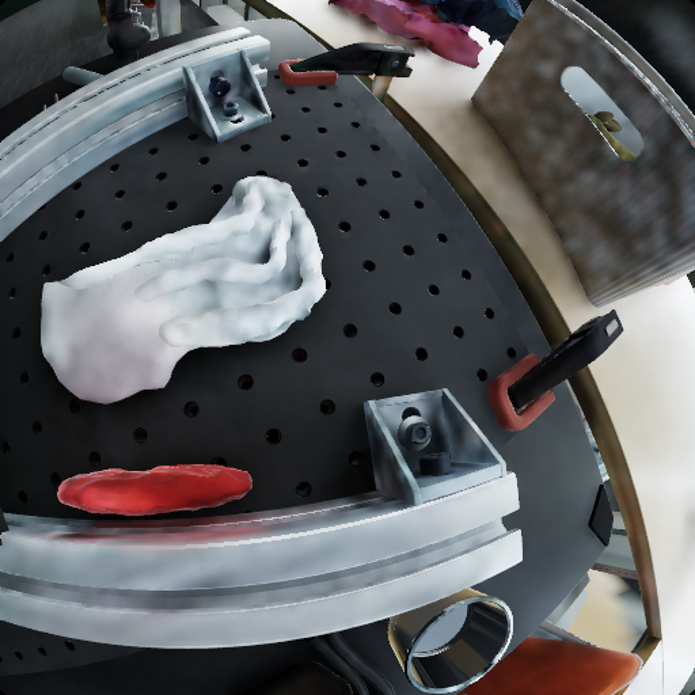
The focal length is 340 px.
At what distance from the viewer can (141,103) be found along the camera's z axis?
0.421 ft

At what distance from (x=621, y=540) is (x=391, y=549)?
1.54 metres

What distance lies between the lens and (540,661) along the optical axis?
0.22 metres

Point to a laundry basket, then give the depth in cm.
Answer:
(584, 189), 21.0 cm

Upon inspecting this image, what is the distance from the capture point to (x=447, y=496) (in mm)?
101

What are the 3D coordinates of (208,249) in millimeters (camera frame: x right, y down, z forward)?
(-56, -39, 123)

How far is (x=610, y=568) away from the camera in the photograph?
2.683 feet

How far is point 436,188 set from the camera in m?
0.21

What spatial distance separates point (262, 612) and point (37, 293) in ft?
0.57

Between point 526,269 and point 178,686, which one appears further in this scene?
point 526,269

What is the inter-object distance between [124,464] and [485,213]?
0.29 meters

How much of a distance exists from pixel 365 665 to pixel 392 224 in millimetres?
229

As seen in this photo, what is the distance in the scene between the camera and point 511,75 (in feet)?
0.73

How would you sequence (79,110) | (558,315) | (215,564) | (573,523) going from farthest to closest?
(558,315) → (573,523) → (79,110) → (215,564)

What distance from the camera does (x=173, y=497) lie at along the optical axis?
0.09m

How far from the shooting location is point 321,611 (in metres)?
0.08

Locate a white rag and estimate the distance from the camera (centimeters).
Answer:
[255,240], 13.5 centimeters

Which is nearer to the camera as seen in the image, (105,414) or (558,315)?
(105,414)

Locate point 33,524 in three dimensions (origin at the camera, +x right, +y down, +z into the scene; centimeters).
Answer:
(-12.7, 7.2, 7.9)
